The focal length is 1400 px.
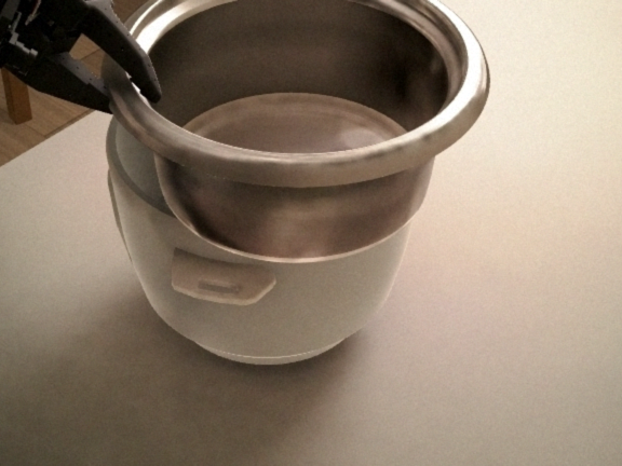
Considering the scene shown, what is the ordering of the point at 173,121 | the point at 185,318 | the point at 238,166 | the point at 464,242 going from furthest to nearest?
the point at 464,242
the point at 185,318
the point at 173,121
the point at 238,166

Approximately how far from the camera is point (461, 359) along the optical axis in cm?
103.2

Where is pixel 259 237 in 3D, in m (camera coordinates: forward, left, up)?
(0.808, 0.030, -0.003)

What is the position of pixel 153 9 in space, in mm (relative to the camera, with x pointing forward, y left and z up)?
(861, 97, 138)

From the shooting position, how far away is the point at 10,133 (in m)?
2.415

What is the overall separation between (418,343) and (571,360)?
11.4 centimetres

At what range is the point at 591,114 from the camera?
1256 millimetres

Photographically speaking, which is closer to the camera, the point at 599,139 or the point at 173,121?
the point at 173,121

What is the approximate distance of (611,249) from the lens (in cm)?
112.3

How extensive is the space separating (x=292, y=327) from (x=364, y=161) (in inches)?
8.99

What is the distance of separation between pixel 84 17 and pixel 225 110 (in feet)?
0.573

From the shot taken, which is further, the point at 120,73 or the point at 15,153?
the point at 15,153

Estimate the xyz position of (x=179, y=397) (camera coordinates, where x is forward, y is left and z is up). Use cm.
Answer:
(100.3, 9.4, -11.8)

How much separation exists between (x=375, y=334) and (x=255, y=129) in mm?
208

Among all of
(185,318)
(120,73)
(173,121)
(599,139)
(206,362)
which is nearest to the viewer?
(120,73)

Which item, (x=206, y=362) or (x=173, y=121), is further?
(x=206, y=362)

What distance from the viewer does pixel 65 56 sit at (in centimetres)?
81.1

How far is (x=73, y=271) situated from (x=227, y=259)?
0.241 m

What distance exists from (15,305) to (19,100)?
1390mm

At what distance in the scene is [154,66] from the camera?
864 millimetres

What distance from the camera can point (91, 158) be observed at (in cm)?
120.4

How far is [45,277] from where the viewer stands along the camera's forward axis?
1.093 metres

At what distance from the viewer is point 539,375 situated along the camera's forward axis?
1.021m
